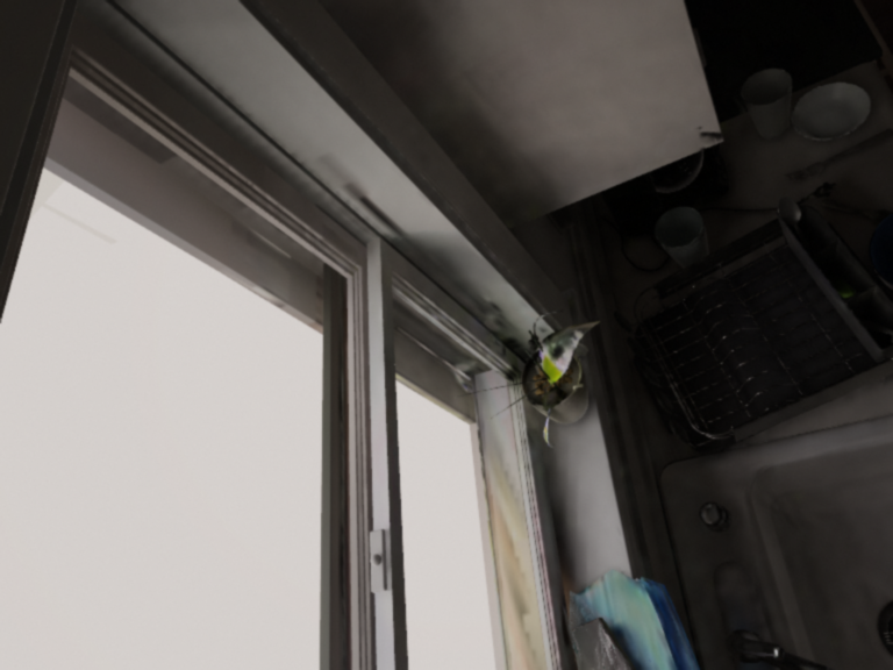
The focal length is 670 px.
> With the gripper opened to 0.11 m, will the cup @ 774,83 fit between the fingers? Reply YES or NO.
YES
> Give an estimate of the overall length of the cup @ 774,83. Answer in a sentence.
The object referred to as the cup @ 774,83 is roughly 0.14 m long.
> How far does the dish rack @ 699,372 lie from the point of view of this shot? Answer in a sentence.
Looking through the camera, the dish rack @ 699,372 is about 1.26 m away.
> I need to know which is nearer the camera, the cup @ 774,83 or the blue cloth @ 642,640. Answer in a sentence.
Between the cup @ 774,83 and the blue cloth @ 642,640, the one closer to the camera is the blue cloth.
> Work out how far the potted plant @ 564,394 is from the camera's viewpoint. Answer in a sentence.
The photo places the potted plant @ 564,394 at a depth of 1.00 m.
